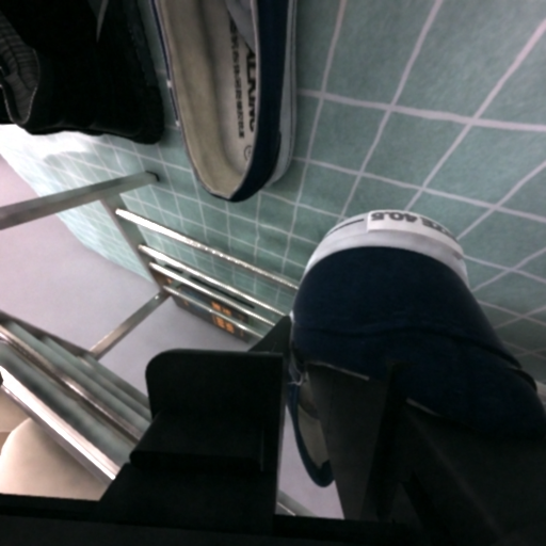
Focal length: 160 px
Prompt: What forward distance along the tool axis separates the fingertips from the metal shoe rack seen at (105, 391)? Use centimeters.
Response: 0.8

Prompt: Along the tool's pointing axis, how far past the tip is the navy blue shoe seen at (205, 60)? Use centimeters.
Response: 4.2

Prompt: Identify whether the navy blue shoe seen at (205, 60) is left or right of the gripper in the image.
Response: left

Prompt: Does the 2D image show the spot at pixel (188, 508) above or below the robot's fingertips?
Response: below

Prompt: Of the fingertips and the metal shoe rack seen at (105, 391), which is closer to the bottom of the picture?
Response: the metal shoe rack seen at (105, 391)

